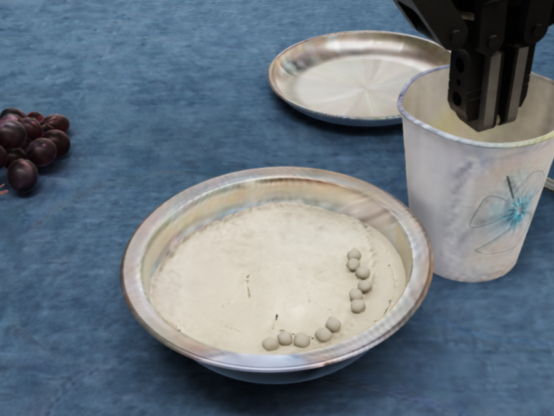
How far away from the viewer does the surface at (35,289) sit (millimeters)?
~370 mm.
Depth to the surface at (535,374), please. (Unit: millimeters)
~313 mm.
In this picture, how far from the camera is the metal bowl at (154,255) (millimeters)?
~342 mm.
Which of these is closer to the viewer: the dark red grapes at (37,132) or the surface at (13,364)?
The surface at (13,364).
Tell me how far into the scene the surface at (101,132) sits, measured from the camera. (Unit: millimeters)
~497 mm.
